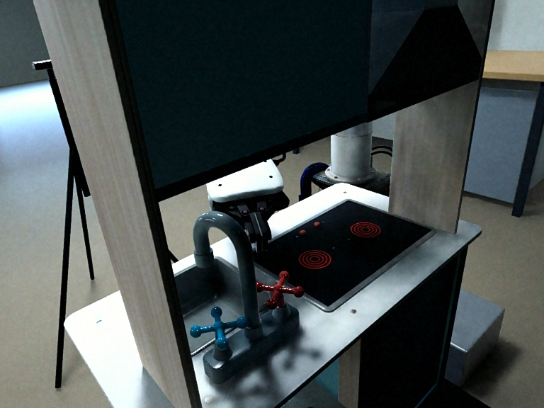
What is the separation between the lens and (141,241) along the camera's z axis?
0.295 meters

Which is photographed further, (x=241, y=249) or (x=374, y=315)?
(x=374, y=315)

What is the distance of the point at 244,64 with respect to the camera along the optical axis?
283 mm

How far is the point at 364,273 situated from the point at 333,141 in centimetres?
45.1

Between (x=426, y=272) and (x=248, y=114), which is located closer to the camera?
(x=248, y=114)

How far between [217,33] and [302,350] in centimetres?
35.1

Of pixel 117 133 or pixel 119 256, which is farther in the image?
pixel 119 256

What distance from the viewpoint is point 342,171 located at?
96.8 centimetres

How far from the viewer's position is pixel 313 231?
687 mm

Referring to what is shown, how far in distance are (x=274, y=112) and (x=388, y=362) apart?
459mm

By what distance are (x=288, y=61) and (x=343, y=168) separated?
672 millimetres

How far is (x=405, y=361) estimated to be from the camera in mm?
657

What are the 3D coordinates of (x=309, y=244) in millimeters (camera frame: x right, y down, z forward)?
(61, 66, 653)

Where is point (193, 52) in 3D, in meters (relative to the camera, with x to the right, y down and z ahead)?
(-0.050, -0.096, 0.253)

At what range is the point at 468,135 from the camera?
1.927 ft

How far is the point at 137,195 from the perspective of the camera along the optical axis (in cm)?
26.6

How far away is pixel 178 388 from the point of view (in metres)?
0.365
